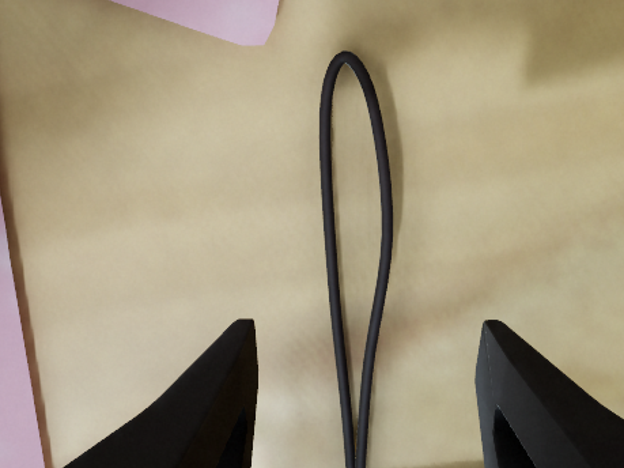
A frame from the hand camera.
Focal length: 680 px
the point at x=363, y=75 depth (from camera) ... 15 cm
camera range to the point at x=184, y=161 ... 16 cm
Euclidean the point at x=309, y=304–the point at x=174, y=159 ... 5 cm
